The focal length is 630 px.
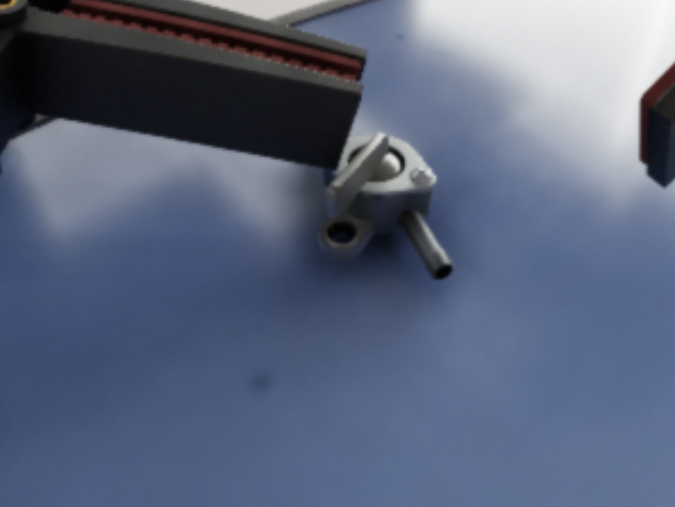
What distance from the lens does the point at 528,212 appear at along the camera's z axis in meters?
0.16

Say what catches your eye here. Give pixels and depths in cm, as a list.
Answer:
- grey metal tap lever (369, 164): 13.9 cm

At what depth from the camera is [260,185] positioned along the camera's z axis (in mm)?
165

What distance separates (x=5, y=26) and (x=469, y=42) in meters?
0.16

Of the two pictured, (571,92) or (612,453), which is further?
(571,92)

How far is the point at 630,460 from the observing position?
11.3 cm

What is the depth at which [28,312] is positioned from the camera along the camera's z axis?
0.448 ft

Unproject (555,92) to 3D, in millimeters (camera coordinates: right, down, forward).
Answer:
(73, -53, 196)

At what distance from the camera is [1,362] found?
0.418 feet

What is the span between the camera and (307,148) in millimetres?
140

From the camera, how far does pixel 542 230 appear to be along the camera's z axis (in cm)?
15.5

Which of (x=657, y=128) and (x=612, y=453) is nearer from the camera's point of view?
(x=657, y=128)

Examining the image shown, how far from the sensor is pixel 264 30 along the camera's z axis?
0.13 metres

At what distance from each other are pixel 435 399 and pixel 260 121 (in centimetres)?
6.9

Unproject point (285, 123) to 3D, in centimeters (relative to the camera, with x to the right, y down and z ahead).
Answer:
(-1.1, -2.8, 13.4)

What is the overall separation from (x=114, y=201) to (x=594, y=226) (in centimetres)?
12.7
